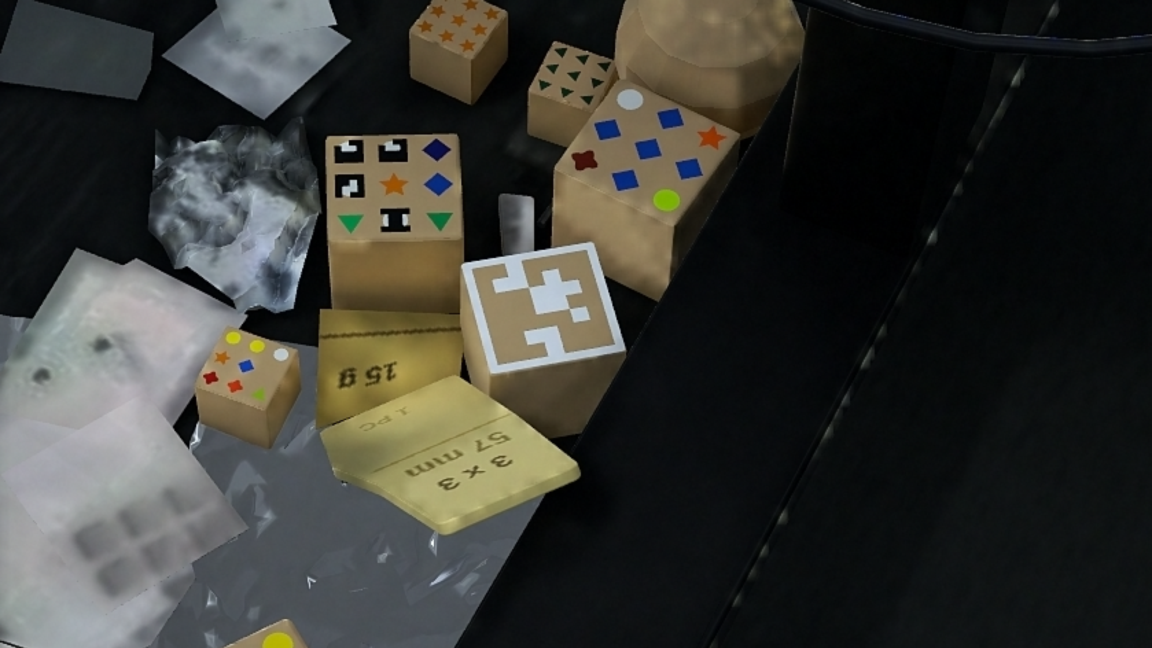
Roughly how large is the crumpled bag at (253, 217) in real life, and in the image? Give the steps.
Real span ≈ 7.1 cm
Endpoints: (148, 227), (321, 211)
Span in pixels = √((321 − 148)² + (227 − 211)²) = 174 px
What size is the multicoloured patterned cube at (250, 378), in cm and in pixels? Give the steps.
Real span ≈ 4.1 cm
Endpoints: (228, 433), (267, 339)
Span in pixels = √((267 − 228)² + (433 − 339)²) = 102 px
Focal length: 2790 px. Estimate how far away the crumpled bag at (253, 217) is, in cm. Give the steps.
Depth = focal length × real span ÷ span in pixels = 2790 × 7.1 ÷ 174 = 113.8 cm
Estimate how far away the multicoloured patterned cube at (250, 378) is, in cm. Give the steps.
Depth = focal length × real span ÷ span in pixels = 2790 × 4.1 ÷ 102 = 112.1 cm
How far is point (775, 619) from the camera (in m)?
1.079
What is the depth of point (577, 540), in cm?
99.6
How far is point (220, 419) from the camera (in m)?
1.095
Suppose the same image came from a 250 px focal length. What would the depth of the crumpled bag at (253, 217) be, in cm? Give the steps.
Depth = focal length × real span ÷ span in pixels = 250 × 7.1 ÷ 174 = 10.2 cm
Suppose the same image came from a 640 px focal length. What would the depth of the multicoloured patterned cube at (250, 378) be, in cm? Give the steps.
Depth = focal length × real span ÷ span in pixels = 640 × 4.1 ÷ 102 = 25.7 cm
